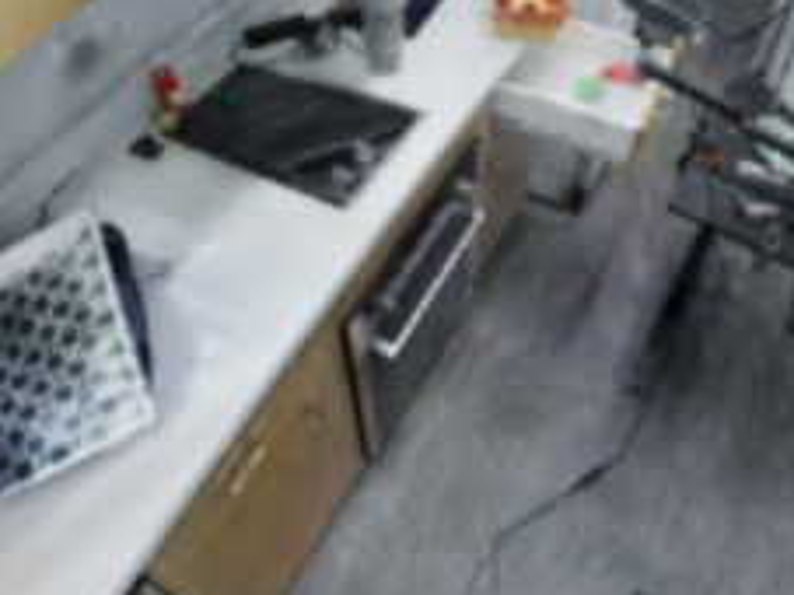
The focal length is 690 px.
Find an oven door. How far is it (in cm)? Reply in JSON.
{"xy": [421, 334], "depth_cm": 166.2}
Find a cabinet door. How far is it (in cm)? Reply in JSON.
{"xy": [278, 526], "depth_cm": 130.2}
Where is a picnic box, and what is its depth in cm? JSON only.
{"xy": [554, 19], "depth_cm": 150.5}
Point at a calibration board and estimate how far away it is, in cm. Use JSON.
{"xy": [22, 418], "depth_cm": 88.2}
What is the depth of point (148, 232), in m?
1.17
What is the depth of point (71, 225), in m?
1.03
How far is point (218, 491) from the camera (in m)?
0.98
